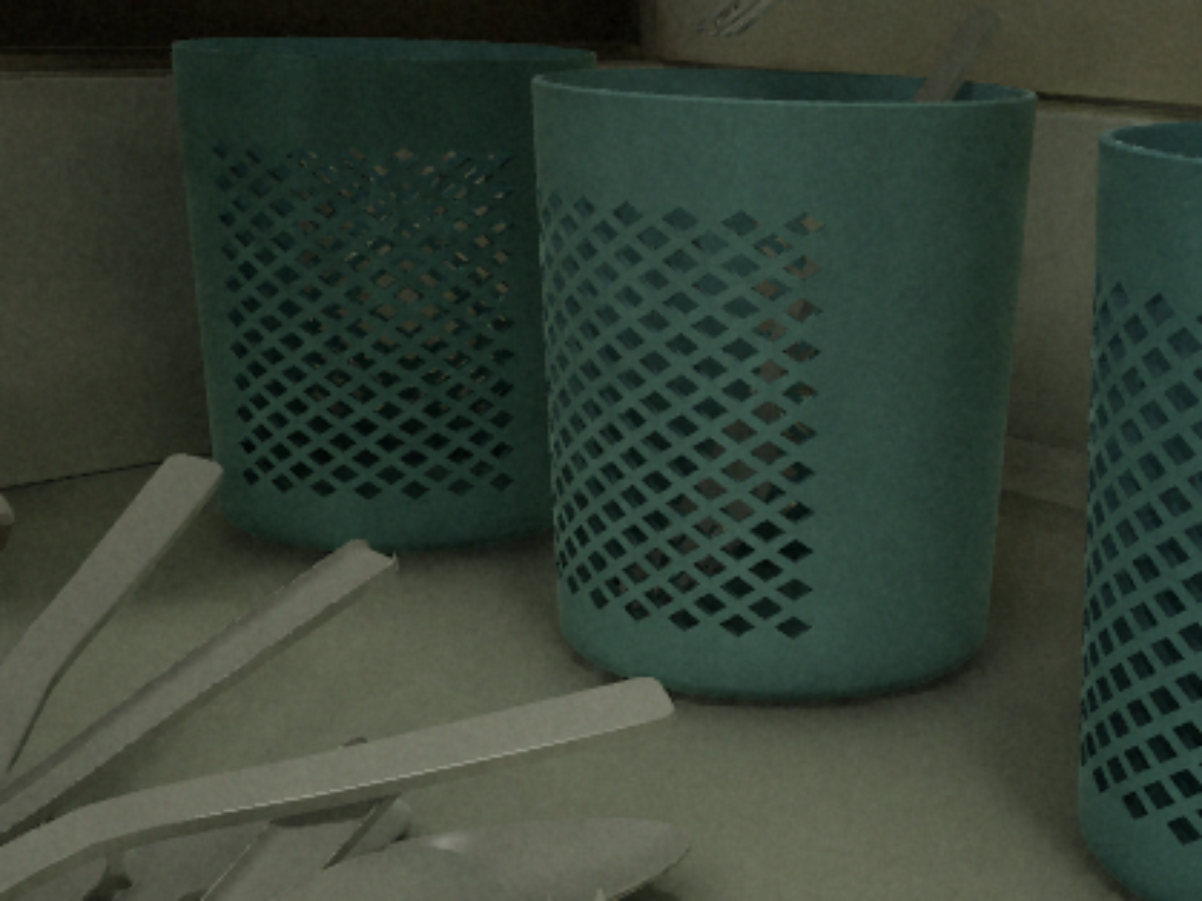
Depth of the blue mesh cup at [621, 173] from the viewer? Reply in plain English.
Estimated at 33.7 cm.
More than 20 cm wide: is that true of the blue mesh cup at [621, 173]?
nope
